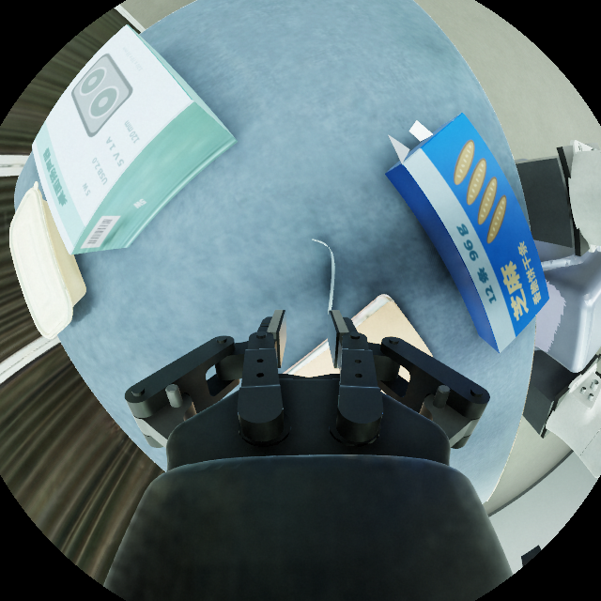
which nearer the surface at (91, 397) vs the lidded container near (34, 285) - the lidded container near (34, 285)
spatial distance the surface at (389, 204) to the blue cookie box near (493, 278) - 117mm
Distance (the lidded container near (34, 285), the surface at (260, 314)) - 315mm
the blue cookie box near (493, 278) camera range - 163mm
less depth (the surface at (260, 314) vs the white teal product box near (111, 189)) - the white teal product box near (111, 189)
the surface at (472, 360) camera range - 243mm
